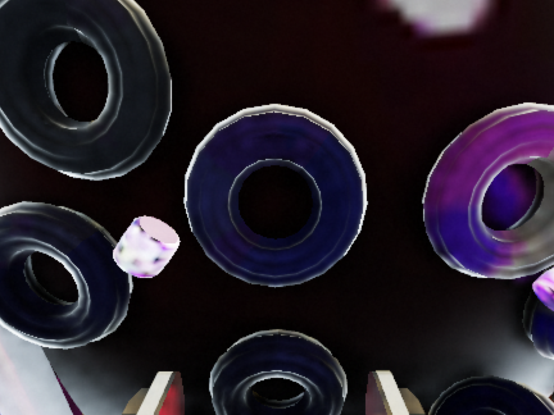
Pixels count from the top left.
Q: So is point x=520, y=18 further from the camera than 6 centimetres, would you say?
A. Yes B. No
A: A
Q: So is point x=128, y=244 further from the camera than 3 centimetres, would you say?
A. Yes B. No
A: A
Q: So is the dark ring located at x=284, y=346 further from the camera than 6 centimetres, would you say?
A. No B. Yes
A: B
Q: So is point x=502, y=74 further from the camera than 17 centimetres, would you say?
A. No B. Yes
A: A
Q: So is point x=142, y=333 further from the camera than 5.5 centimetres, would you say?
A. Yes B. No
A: A
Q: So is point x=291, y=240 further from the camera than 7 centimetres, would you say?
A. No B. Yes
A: B
